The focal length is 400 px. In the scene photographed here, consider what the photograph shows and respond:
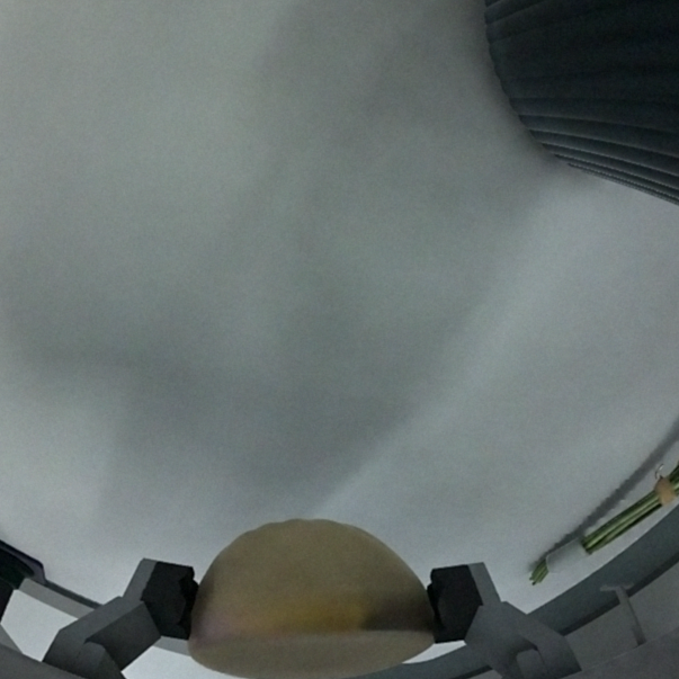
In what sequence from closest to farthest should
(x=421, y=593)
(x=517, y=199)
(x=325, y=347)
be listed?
(x=421, y=593), (x=517, y=199), (x=325, y=347)

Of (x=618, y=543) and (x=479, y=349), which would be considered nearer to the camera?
(x=479, y=349)

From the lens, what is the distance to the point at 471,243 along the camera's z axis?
136mm

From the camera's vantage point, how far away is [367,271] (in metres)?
0.140

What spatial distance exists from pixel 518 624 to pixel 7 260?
0.216 metres

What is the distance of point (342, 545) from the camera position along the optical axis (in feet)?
0.323

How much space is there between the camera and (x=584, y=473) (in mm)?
217

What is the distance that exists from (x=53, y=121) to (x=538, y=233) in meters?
0.184

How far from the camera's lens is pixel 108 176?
11.6 centimetres

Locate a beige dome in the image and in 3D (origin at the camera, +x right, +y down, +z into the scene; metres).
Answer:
[359,600], at (0.005, 0.062, 0.082)

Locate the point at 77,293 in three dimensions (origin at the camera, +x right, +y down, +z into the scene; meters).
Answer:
(-0.106, -0.017, 0.138)

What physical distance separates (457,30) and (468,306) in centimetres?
10.0

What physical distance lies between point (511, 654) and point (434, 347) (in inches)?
4.50

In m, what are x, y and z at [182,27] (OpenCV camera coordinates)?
(-0.049, -0.097, 0.092)

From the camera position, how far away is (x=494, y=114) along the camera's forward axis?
0.112 metres

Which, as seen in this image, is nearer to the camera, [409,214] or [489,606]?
[489,606]

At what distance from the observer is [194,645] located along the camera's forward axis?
8.4cm

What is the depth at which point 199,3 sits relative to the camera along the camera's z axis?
0.088 metres
